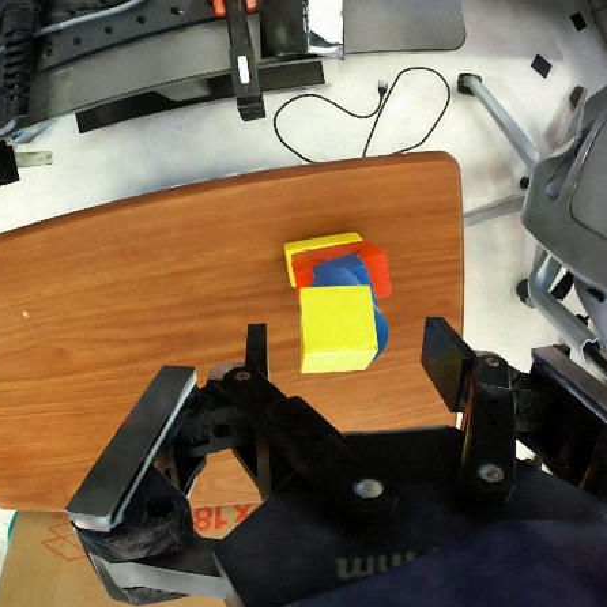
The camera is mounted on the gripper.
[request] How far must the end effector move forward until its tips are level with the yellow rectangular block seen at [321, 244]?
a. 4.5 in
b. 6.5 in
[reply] b
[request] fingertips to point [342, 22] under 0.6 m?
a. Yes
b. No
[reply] a
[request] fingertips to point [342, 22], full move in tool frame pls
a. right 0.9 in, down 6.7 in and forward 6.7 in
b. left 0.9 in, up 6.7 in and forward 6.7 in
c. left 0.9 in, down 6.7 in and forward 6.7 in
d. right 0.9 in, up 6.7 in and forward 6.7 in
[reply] d
